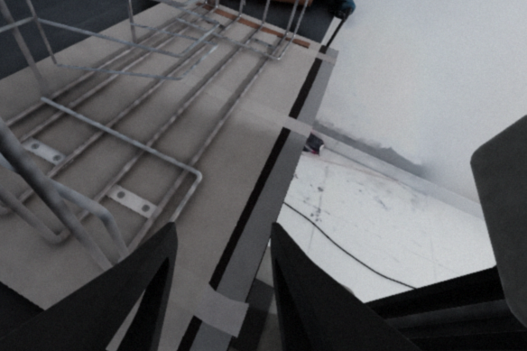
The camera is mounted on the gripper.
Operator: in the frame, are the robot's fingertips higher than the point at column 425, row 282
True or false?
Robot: True
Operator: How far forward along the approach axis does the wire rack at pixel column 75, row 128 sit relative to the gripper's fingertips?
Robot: 6.1 inches
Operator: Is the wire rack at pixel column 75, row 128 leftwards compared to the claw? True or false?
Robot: True
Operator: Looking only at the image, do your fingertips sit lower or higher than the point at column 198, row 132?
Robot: Lower
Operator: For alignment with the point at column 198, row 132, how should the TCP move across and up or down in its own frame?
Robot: Left by 1.5 inches / down by 0.9 inches
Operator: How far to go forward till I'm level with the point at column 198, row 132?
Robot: 7.1 inches
